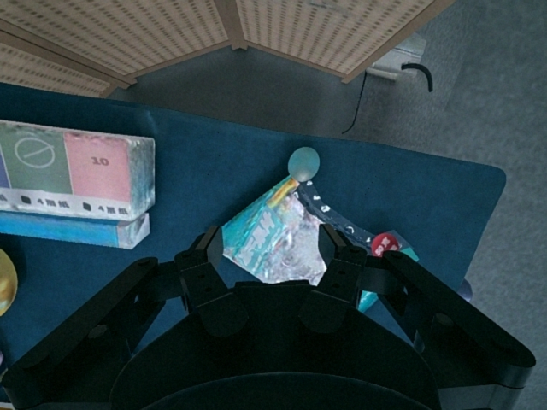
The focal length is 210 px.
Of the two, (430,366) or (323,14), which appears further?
(323,14)

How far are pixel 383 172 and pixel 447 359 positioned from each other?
0.686ft

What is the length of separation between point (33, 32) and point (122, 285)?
0.80 metres

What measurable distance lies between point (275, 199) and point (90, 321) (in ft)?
0.55

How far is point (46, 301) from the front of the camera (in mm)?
279

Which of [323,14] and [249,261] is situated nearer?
[249,261]

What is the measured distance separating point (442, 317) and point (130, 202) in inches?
8.91

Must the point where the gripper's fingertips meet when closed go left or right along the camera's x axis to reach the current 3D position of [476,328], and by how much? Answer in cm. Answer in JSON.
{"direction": "right", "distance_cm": 6.3}

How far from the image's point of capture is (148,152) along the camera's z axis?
0.21m

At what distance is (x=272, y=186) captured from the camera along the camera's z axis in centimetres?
24.2

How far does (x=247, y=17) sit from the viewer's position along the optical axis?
0.65 meters

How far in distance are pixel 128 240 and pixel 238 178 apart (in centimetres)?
12.7

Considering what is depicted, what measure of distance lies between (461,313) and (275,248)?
0.563 feet

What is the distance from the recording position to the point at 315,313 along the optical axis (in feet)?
0.20

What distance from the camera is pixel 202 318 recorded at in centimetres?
5.9

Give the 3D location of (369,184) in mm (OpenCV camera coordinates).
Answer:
(110, -24, 244)

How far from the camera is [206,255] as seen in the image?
0.12 m

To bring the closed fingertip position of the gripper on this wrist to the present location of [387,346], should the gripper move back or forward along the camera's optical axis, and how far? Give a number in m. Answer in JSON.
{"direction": "back", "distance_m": 0.096}

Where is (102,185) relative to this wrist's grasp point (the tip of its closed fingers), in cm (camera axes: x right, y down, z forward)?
(-15.0, -4.0, 3.3)

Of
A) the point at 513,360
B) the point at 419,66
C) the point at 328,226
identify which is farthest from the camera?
the point at 419,66

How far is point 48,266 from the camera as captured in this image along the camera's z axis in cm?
26.5

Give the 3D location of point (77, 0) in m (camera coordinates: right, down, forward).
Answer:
(-0.427, -0.446, 0.462)

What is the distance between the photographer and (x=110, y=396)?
51 millimetres

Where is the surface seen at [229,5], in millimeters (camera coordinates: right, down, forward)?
(-126, -573, 609)

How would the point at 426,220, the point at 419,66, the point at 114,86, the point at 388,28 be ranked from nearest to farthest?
the point at 426,220 → the point at 388,28 → the point at 419,66 → the point at 114,86

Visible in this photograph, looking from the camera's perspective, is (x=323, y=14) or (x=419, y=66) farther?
(x=419, y=66)

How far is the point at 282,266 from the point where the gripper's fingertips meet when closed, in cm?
9.4
